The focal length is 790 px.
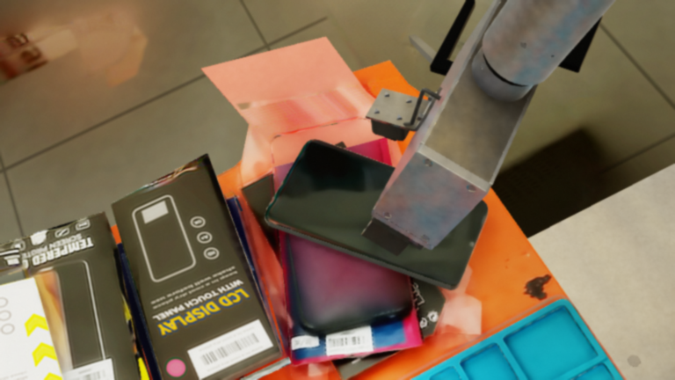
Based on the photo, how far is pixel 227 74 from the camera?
711mm

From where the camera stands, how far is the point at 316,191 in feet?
2.023

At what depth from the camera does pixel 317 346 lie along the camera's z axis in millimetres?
564

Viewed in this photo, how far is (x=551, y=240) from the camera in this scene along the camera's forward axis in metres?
0.907

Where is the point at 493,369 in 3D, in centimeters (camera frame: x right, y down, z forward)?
(10.8, 12.4, 54.6)

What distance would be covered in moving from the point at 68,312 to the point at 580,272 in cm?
57.8

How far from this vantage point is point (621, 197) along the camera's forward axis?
0.920 m

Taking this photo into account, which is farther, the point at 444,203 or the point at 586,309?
the point at 586,309

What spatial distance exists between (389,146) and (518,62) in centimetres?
24.8

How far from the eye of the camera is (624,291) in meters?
0.865

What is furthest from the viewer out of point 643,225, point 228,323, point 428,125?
point 643,225

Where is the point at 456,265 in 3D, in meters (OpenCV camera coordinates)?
(0.086, 0.054, 0.570)

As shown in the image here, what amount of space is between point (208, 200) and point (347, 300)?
12.6 cm

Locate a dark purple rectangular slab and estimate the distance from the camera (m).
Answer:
(345, 298), 0.579 m

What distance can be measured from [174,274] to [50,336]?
0.305ft

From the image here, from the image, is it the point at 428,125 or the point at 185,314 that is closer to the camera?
the point at 428,125

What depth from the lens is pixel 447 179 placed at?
1.367 ft

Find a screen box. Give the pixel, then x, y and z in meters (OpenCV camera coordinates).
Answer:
(192, 283), at (-0.101, 0.065, 0.550)

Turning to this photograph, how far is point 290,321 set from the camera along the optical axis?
576 millimetres
